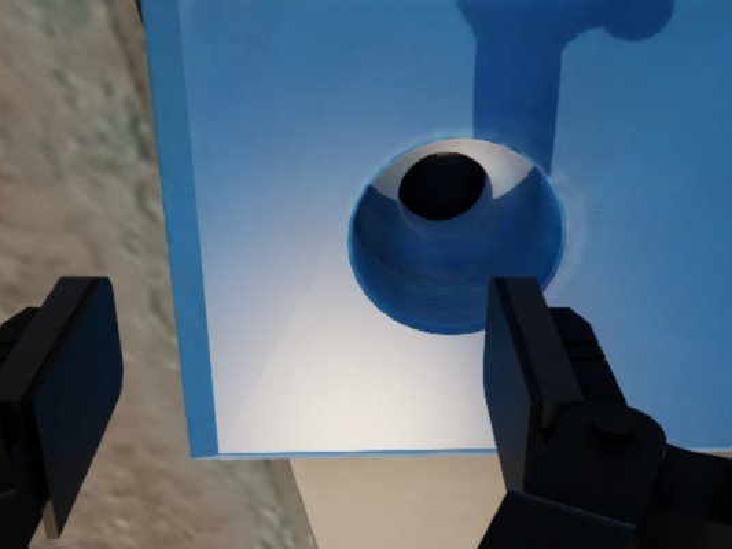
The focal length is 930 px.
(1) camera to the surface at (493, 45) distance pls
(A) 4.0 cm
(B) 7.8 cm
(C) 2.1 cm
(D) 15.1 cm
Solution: D
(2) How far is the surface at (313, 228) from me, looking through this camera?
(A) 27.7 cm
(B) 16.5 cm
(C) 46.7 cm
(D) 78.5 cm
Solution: B
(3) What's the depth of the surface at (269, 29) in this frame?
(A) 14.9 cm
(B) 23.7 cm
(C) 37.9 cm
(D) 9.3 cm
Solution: A
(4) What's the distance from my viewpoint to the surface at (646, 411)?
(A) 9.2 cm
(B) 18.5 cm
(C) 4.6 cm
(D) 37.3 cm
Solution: B
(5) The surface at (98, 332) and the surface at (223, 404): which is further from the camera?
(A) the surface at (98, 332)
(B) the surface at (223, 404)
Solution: B
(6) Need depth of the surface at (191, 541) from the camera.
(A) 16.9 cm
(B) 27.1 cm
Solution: B
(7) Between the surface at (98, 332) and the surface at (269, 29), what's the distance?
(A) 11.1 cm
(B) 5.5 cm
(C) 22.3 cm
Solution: B
